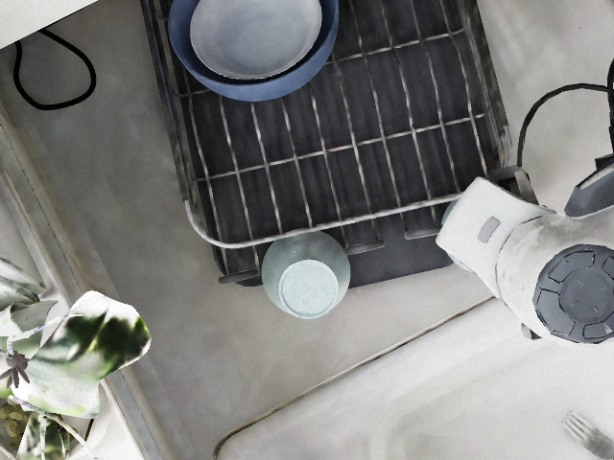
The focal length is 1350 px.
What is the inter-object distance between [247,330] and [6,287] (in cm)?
40.3

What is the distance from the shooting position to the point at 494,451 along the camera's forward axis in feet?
5.034

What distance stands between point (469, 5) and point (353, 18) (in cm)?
12.1

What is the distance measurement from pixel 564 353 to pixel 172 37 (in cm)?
58.0

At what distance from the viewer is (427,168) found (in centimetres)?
138.1

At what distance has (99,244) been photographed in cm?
140.4

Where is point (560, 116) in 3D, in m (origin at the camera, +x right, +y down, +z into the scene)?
(0.265, -0.119, 1.407)

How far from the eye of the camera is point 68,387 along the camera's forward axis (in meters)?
0.923

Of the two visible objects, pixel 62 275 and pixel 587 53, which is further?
pixel 587 53

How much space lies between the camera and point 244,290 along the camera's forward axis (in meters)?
1.389

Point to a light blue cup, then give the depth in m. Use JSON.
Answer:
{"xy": [302, 263], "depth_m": 1.215}

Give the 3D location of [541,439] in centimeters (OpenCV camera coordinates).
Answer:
(26.7, 23.9, 153.5)

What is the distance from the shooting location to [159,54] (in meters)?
1.373

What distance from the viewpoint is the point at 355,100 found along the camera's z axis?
4.580 feet

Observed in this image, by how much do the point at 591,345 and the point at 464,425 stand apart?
0.648 meters

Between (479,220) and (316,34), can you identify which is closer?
(479,220)

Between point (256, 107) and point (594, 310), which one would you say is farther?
point (256, 107)

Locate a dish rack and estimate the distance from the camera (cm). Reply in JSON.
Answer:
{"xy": [484, 53], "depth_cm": 129.6}

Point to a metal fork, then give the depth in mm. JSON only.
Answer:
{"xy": [599, 448], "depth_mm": 1528}

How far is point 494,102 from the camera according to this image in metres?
1.326
